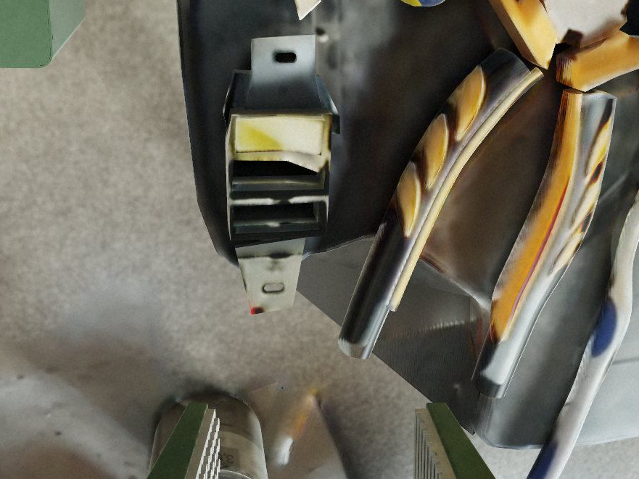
How far is point 550,237 from where the picture was taken?
A) 12.8 cm
B) 8.7 cm
C) 27.9 cm
D) 18.9 cm
-> C
How far is the black switch module at 283,117 from where the picture was taken?
A) 45.7 cm
B) 23.8 cm
-> B
How far is point 249,287 from where the picture was taken?
A) 26.9 cm
B) 38.6 cm
C) 13.1 cm
D) 18.8 cm
-> A
How far is point 629,302 from where the picture was taken?
A) 29.8 cm
B) 7.3 cm
C) 14.8 cm
-> A
How far is point 266,157 from where the picture was taken?
A) 15.3 cm
B) 24.5 cm
C) 39.3 cm
-> B
How far is point 262,122 from where the picture was taken?
A) 23.8 cm
B) 66.8 cm
C) 47.4 cm
D) 33.6 cm
-> A
